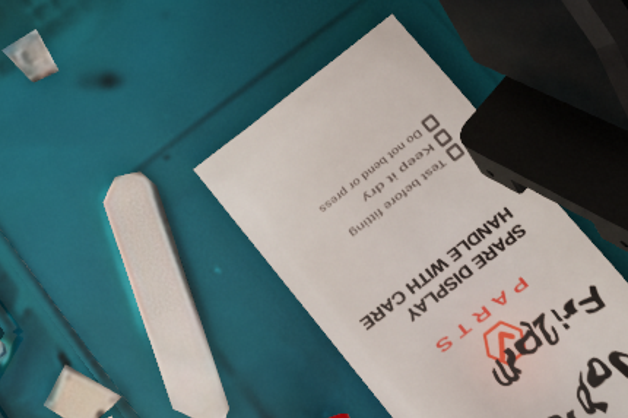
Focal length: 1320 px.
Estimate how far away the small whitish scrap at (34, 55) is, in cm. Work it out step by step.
True size ≈ 1.3 cm
Edges: (17, 66), (47, 49)
Size in the image = √((47 - 17)² + (66 - 49)²) = 34 px
Distance from the camera = focal length × true size / size in the image = 1320 × 1.3 / 34 = 50.5 cm
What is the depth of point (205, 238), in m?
0.469
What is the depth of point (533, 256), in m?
0.448
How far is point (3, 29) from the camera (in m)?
0.498
